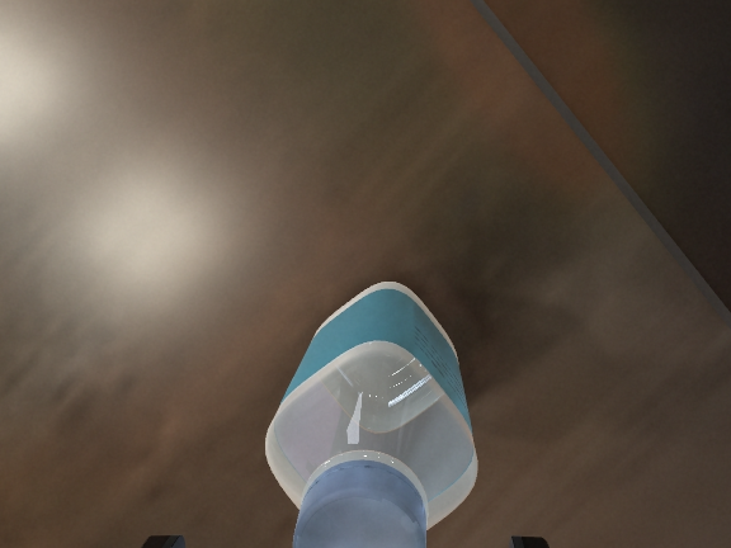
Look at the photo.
Measured from the camera, the point at (380, 298) is 28.9 centimetres away.
In camera coordinates, the point at (149, 544) has a depth of 14.8 centimetres.
Ranking the point at (297, 381) and the point at (353, 535) by depth, the farther comes out as the point at (297, 381).
